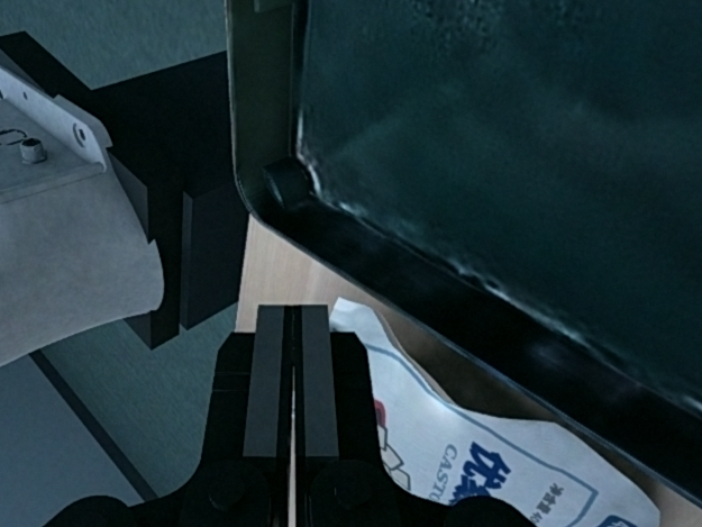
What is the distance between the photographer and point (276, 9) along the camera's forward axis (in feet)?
0.886

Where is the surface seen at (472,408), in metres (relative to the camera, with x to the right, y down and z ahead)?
(0.058, 0.070, 0.311)

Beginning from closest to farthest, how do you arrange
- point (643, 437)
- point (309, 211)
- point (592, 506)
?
point (643, 437) < point (592, 506) < point (309, 211)

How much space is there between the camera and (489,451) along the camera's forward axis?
0.264 metres

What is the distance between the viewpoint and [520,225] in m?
0.244

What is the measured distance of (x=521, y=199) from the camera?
0.784 feet

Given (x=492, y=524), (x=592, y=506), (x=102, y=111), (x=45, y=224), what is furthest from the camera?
(x=102, y=111)

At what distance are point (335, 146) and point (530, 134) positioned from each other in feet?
0.314

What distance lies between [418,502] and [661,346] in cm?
16.1

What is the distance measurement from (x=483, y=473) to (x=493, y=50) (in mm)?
165

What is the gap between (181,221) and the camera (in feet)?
1.439

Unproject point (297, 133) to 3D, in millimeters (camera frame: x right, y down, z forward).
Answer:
(-26, -61, 307)

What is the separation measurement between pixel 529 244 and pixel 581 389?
0.180 ft

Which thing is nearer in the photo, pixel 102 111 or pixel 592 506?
pixel 592 506

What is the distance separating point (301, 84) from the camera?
0.956ft

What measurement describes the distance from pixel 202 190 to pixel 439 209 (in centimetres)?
20.9

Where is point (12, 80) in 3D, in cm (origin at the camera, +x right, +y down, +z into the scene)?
(-24.9, -13.5, 46.4)

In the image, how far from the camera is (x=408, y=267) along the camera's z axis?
0.278m

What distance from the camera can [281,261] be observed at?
371 millimetres

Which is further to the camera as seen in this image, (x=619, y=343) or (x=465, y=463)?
(x=465, y=463)

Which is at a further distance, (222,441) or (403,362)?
(403,362)

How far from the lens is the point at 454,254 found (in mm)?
271

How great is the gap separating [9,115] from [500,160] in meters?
0.384
